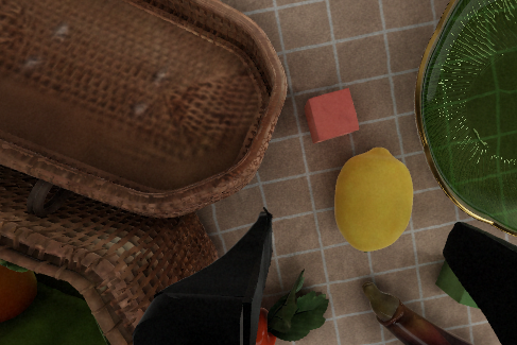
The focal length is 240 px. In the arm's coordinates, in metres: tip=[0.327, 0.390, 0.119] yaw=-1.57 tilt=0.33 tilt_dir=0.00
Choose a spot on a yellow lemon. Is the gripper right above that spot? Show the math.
Yellow lemon: at (388, 196)
Spot straight below the gripper: (322, 195)
Gap right in the image ≈ 0.037 m
Gap up in the image ≈ 0.011 m
Image right, in the arm's axes = (cos(yaw), sin(yaw)) = (cos(-1.57), sin(-1.57)) = (0.001, -1.000)
Image up, in the arm's axes = (-sin(yaw), cos(yaw)) = (1.000, 0.001)
Move = gap right × image right + gap up × image up = 0.037 × (0.001, -1.000) + 0.011 × (1.000, 0.001) = (0.011, -0.037) m
New position = tip + move = (0.327, 0.390) + (0.011, -0.037) = (0.338, 0.353) m
Length of the move = √(0.011² + (-0.037)²) = 0.039 m
Lined up (within 0.02 m)? 0.039 ≥ 0.02, so no
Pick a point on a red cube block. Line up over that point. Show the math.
Red cube block: at (327, 107)
Spot straight below the gripper: (322, 195)
Gap right in the image ≈ -0.009 m, ignoring height (the point only appears right of the landing spot because of the viewpoint)
Gap up in the image ≈ 0.078 m
Image right, in the arm's axes = (cos(yaw), sin(yaw)) = (cos(-1.57), sin(-1.57)) = (0.001, -1.000)
Image up, in the arm's axes = (-sin(yaw), cos(yaw)) = (1.000, 0.001)
Move = gap right × image right + gap up × image up = -0.009 × (0.001, -1.000) + 0.078 × (1.000, 0.001) = (0.078, 0.009) m
New position = tip + move = (0.327, 0.390) + (0.078, 0.009) = (0.405, 0.399) m
Length of the move = √(0.078² + 0.009²) = 0.079 m
Already lined up (within 0.02 m)? 0.079 ≥ 0.02, so no
